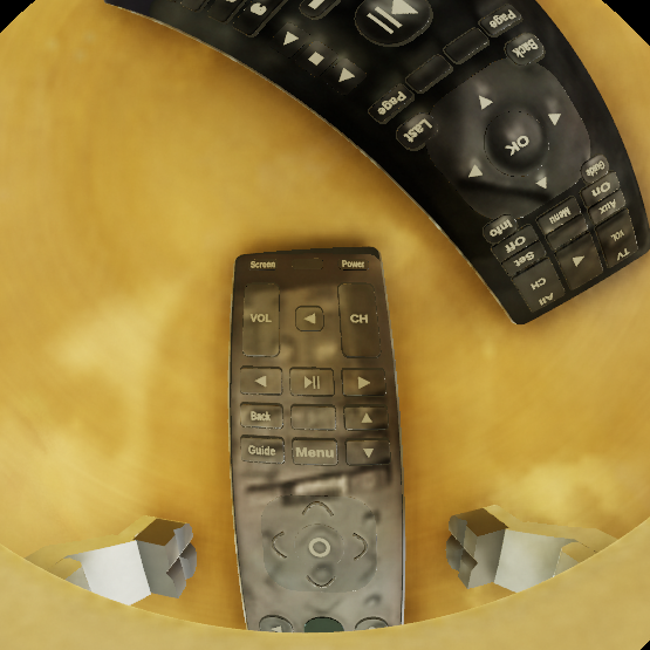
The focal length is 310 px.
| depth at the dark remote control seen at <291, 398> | 0.078 m |
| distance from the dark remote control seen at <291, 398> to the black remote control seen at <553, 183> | 0.086 m |
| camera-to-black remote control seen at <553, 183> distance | 0.053 m |
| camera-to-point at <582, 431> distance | 0.076 m |
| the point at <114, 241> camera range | 0.088 m |
